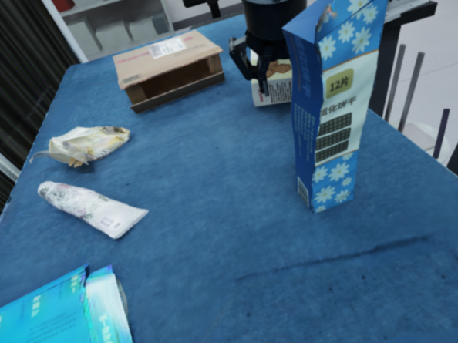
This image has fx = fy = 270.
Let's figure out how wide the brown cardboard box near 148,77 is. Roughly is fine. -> 0.20 metres
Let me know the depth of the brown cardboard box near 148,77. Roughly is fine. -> 0.49 metres
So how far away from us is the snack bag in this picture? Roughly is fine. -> 0.43 metres
